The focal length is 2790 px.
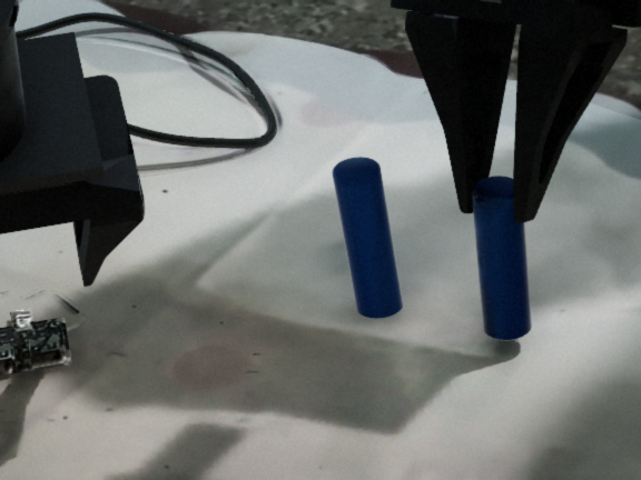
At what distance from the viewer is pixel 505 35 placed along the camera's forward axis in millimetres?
1039

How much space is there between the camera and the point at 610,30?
101.1 cm

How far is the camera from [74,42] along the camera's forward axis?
1003 mm

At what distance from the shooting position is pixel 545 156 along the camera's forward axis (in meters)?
1.025

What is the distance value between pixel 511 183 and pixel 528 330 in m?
0.061

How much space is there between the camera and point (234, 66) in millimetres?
1250

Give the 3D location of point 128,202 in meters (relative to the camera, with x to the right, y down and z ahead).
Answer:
(-0.068, -0.013, 0.986)

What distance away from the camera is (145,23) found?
1.284 metres

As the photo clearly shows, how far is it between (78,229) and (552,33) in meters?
0.200

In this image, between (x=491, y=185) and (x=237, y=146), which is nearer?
(x=491, y=185)

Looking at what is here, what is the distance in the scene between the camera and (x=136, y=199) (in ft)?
3.233

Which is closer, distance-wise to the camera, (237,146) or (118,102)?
(118,102)

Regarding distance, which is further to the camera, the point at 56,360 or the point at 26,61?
the point at 56,360

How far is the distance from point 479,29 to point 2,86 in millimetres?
180

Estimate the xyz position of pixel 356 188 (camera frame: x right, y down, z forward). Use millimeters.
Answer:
(14, -20, 1051)

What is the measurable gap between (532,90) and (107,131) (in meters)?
0.154

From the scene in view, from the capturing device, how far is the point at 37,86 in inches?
38.97
